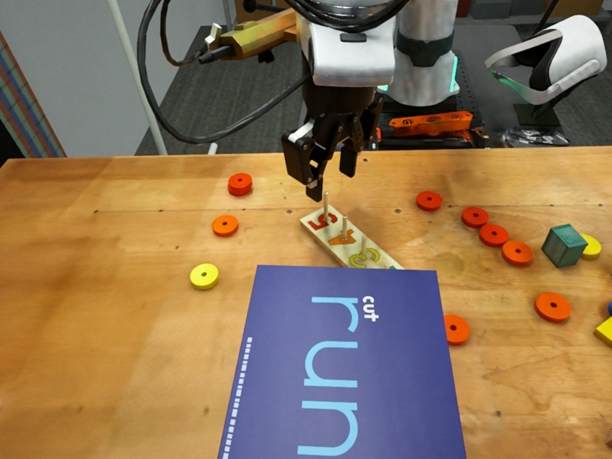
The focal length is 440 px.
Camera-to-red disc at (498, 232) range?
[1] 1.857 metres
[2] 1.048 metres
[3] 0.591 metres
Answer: [3] 0.591 metres
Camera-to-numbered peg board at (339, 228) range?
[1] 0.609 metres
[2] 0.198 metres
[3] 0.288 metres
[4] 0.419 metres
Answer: [1] 0.609 metres
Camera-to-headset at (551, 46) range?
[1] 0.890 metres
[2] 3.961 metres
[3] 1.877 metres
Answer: [1] 0.890 metres
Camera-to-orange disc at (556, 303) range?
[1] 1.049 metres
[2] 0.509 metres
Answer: [2] 0.509 metres
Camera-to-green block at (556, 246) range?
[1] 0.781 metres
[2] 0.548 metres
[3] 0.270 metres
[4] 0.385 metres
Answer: [2] 0.548 metres
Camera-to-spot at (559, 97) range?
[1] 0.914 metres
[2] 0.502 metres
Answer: [1] 0.914 metres
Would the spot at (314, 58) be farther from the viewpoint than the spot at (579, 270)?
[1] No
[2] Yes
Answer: [1] No
